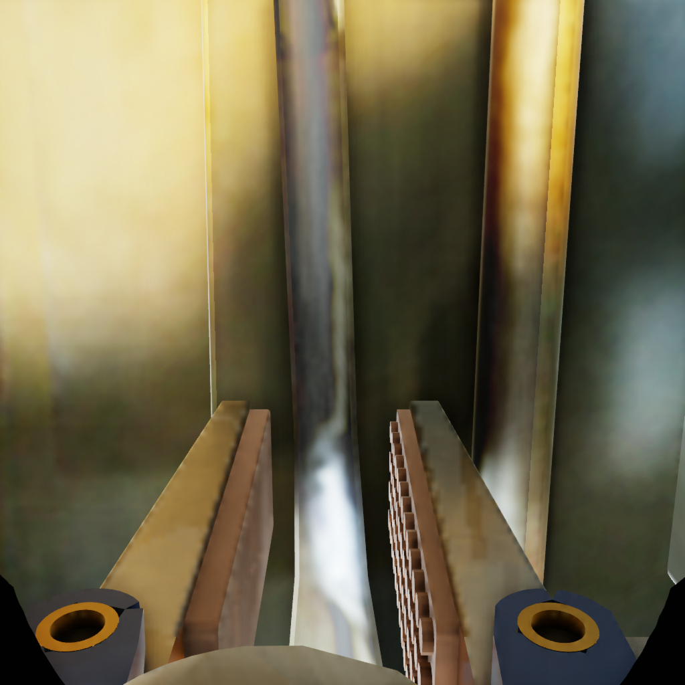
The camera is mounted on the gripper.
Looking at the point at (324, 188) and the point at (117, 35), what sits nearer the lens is the point at (324, 188).
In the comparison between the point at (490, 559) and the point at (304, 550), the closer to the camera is the point at (490, 559).
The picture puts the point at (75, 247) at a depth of 169 millimetres.
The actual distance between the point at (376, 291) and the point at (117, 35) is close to 79 millimetres.
